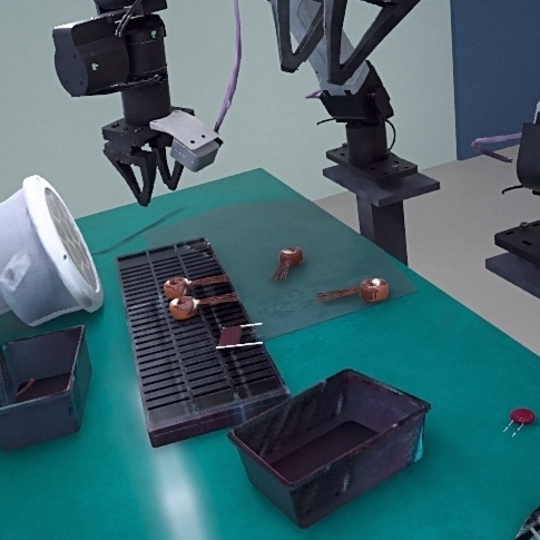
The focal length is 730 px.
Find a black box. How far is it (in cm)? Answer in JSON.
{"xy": [318, 455], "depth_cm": 63.1}
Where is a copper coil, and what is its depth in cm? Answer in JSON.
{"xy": [372, 288], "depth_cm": 84.9}
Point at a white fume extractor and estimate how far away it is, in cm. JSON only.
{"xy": [18, 267], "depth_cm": 89.8}
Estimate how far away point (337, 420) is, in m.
0.660
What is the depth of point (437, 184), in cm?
111.5
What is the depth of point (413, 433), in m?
0.588
